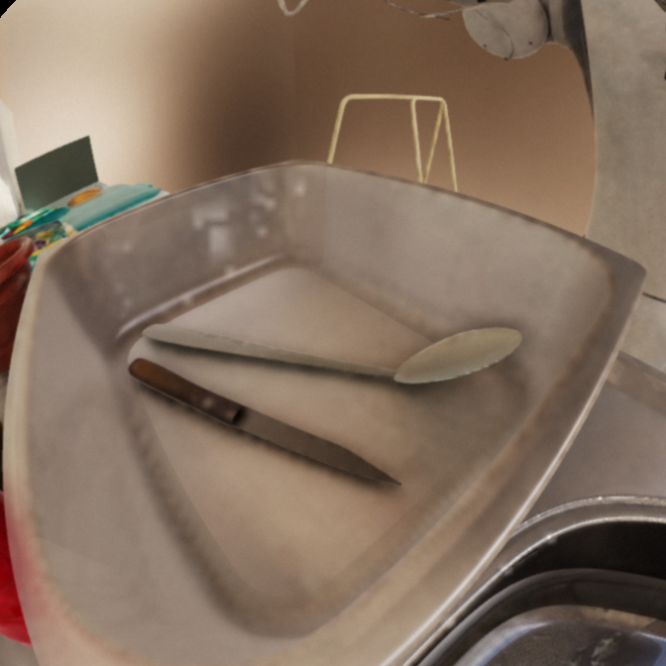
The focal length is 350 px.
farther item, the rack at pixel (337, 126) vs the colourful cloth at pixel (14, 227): the rack
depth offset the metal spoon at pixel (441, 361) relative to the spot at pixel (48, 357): 3.0 inches
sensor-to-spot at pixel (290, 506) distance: 6.1 inches
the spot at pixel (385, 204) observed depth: 10.0 inches
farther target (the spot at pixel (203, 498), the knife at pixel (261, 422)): the knife at pixel (261, 422)
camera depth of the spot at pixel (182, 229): 11.1 inches
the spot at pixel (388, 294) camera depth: 11.1 inches
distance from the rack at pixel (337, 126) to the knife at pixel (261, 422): 49.6 inches
